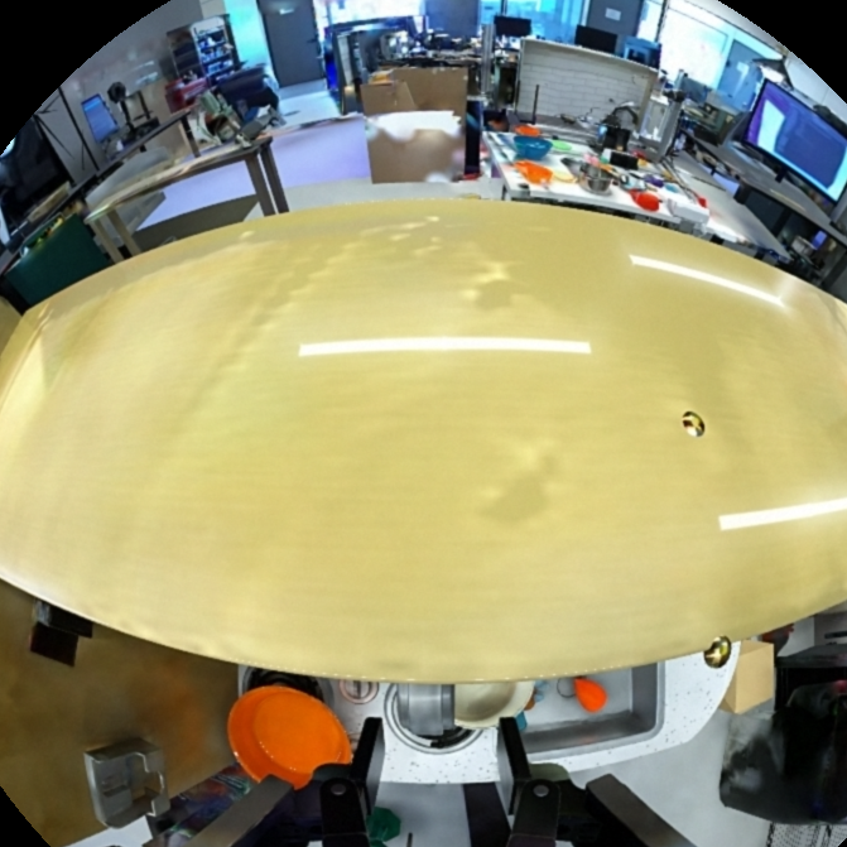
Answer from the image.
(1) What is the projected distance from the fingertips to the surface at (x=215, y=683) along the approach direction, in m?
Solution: 0.231
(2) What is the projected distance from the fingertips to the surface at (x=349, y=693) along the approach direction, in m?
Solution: 0.280
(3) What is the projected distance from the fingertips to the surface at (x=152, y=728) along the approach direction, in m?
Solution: 0.099
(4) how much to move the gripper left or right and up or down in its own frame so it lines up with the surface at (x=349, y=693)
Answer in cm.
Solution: left 12.0; down 18.1
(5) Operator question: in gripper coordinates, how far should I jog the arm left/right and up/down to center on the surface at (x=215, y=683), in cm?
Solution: left 28.9; down 16.7
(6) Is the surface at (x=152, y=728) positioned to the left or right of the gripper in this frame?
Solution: left
